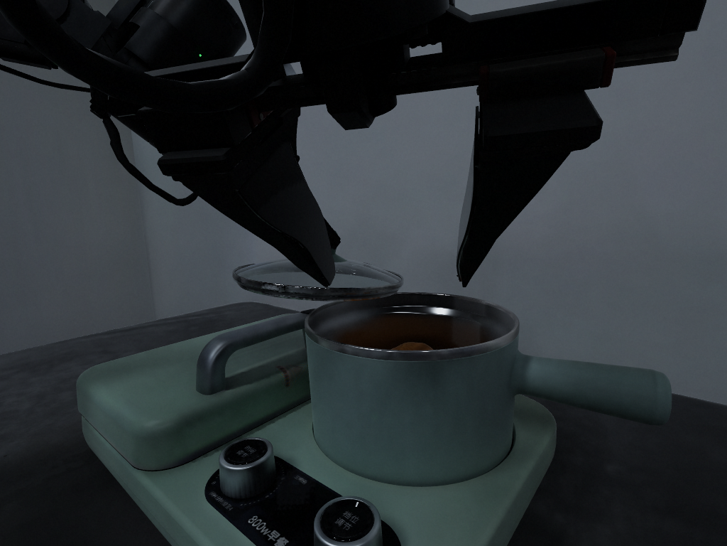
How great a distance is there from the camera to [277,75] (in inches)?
4.98

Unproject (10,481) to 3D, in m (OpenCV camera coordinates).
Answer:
(-0.307, 0.181, 0.337)

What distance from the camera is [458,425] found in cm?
23.0

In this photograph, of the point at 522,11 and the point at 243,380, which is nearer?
the point at 522,11

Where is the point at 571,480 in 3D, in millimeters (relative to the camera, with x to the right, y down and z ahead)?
(169, 169, 315)

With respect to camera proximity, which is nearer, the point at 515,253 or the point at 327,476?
the point at 327,476

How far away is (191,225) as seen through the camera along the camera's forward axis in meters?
1.179

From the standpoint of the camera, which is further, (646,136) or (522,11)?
(646,136)

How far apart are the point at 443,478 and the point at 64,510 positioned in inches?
11.61

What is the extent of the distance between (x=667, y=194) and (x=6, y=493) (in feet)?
2.306

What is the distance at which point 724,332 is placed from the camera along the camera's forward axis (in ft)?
1.380

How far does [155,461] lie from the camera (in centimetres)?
25.4

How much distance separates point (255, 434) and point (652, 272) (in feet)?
1.531

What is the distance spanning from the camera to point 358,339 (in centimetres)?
36.1

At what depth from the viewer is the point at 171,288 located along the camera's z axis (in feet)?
4.397

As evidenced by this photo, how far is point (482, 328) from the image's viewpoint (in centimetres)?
32.7

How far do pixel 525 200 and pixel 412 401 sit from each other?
0.487ft

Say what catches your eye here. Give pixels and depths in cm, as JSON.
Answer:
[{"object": "green small pot", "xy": [461, 404], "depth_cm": 22.8}]
